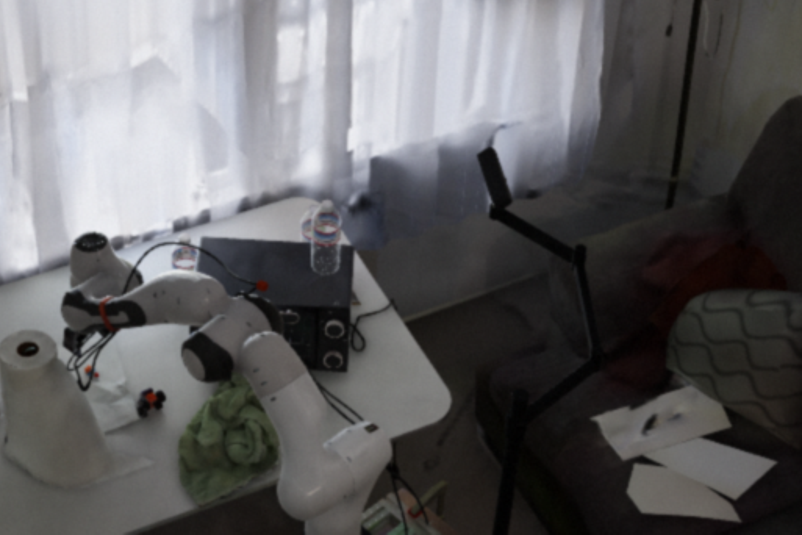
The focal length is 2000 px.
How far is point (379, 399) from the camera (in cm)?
449.6
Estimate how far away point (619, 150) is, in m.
5.661
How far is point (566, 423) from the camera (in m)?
4.879
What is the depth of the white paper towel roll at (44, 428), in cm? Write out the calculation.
Actual size ≈ 22.2 cm
Edges: (9, 457), (85, 395)
Size in pixels = √((85 − 9)² + (457 − 395)²) = 98 px
Depth = focal length × actual size / size in pixels = 2000 × 22.2 / 98 = 453.1 cm
